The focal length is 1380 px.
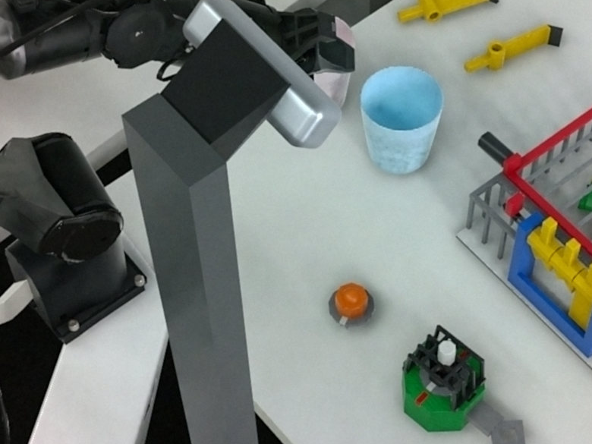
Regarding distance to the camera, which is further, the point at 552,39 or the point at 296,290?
the point at 552,39

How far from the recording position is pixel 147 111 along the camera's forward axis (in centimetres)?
61.0

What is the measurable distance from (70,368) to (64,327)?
3.9 cm

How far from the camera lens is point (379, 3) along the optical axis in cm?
171.7

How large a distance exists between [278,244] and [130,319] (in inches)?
6.02

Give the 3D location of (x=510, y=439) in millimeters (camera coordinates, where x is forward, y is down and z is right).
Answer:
(1160, 182, 180)

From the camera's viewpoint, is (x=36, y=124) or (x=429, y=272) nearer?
(x=429, y=272)

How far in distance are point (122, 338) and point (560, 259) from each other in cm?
38.7

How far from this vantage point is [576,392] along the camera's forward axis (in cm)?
118.2

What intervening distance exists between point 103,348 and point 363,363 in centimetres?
22.9

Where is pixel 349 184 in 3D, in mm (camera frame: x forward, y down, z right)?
(1306, -35, 50)

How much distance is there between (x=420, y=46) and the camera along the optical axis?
139.6cm

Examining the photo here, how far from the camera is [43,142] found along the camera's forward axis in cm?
112.5

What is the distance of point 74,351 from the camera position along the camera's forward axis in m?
1.216

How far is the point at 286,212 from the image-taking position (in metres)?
1.291

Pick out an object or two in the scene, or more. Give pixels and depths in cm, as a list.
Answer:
- yellow toothed cylinder (545, 252): 115.2 cm
- green octagonal block (481, 415): 114.3 cm
- orange faceted knob (347, 302): 119.8 cm
- blue cup (408, 103): 130.9 cm
- black slatted bracket (419, 358): 115.3 cm

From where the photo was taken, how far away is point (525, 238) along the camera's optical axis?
1.164 m

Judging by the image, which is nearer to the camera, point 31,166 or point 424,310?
point 31,166
